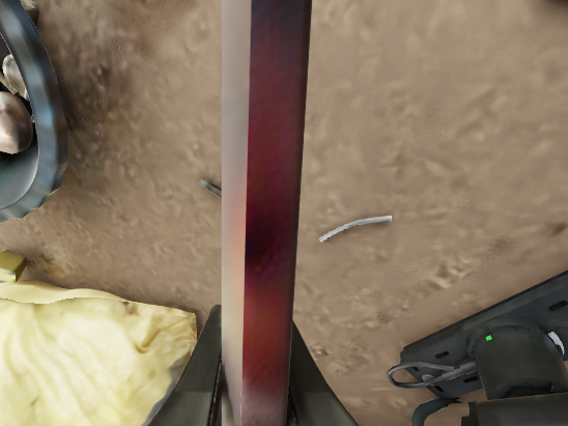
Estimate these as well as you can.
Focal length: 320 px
(1) The spot at pixel <112, 273> or the long thin plate at <255, 333>: which one is nearer the camera?
A: the spot at pixel <112, 273> B: the long thin plate at <255, 333>
Solution: B
(2) Can you tell me which is farther away, the spot at pixel <157, 187> or the spot at pixel <288, 199>?
A: the spot at pixel <157, 187> B: the spot at pixel <288, 199>
Solution: A
(3) Depth to the spot at pixel <561, 52>, please.
A: 230 millimeters B: 398 millimeters
Solution: A
(4) I'd like to know how much farther the spot at pixel <179, 196> is than the spot at pixel <552, 50> from where the camera is.
A: 191 millimeters B: 133 millimeters
Solution: B
